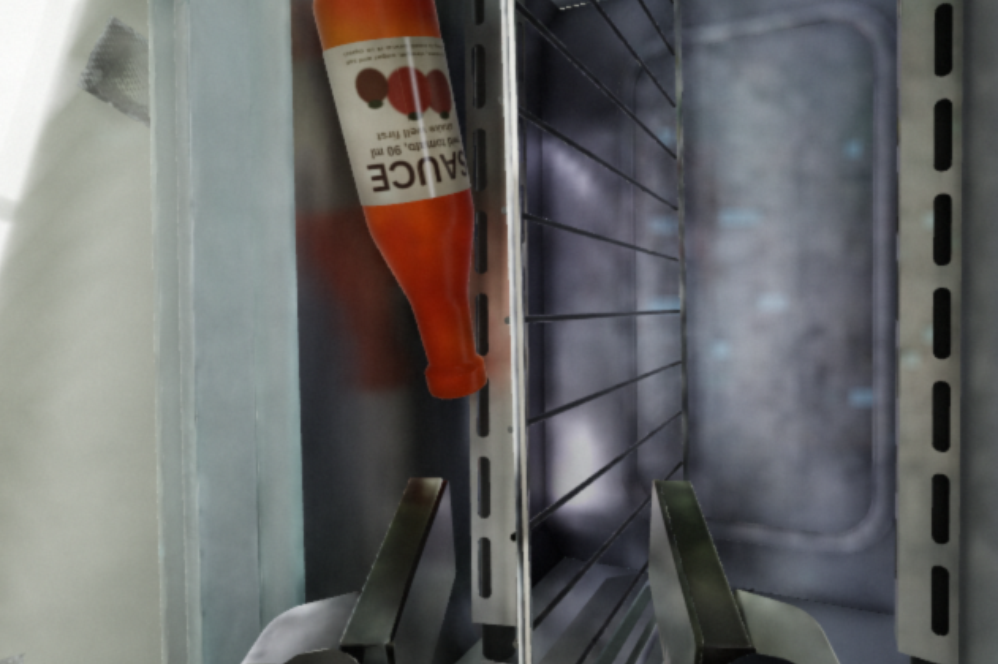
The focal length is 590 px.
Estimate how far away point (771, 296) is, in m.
0.23
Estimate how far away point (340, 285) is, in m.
0.15
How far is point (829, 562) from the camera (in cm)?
22.0
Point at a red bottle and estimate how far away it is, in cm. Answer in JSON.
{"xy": [407, 209], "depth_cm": 14.7}
